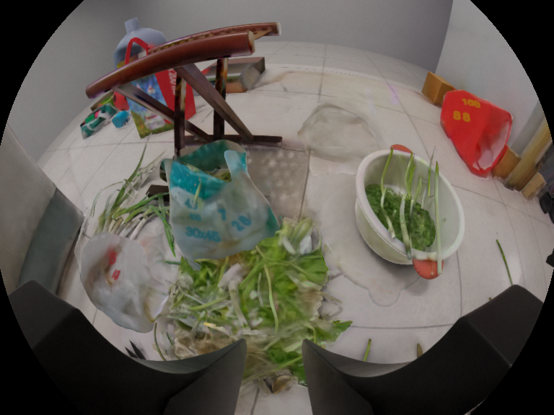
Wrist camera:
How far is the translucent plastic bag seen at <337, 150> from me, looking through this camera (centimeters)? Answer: Around 44.2 cm
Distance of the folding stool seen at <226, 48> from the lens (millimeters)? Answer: Around 155 mm
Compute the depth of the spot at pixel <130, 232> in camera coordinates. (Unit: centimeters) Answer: Around 39.0 cm
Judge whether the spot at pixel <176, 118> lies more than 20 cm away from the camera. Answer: Yes
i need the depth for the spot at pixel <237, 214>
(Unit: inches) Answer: Around 10.8 in
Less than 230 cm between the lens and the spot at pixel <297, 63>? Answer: Yes
